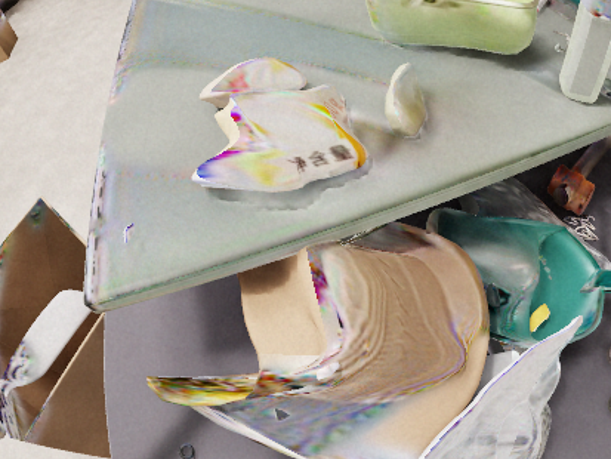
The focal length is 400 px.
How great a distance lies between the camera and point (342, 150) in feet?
1.39

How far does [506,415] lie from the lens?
0.36 m

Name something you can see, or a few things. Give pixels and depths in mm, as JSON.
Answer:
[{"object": "straw hat", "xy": [416, 351], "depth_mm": 373}, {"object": "white plastic bag", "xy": [528, 379], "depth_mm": 353}, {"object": "snack bag", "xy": [280, 136], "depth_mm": 409}]

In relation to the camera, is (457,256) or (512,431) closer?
(512,431)

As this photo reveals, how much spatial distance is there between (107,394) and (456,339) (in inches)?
19.11

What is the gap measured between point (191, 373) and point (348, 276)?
0.29 m

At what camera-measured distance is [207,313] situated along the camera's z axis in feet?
1.91

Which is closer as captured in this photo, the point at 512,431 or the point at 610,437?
the point at 512,431

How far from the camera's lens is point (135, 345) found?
561 millimetres

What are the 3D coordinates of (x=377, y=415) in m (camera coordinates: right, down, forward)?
(0.076, 0.192, 0.384)

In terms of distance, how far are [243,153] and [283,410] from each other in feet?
0.92

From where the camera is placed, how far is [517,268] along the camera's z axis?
1.578 ft

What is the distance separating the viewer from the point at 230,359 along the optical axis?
0.54m

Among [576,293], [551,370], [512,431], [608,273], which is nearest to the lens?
[512,431]

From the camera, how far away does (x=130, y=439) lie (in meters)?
0.48

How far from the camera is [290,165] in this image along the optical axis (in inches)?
16.00

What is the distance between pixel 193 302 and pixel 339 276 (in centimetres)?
29.9

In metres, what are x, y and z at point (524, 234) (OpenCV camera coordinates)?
(0.299, 0.012, 0.496)
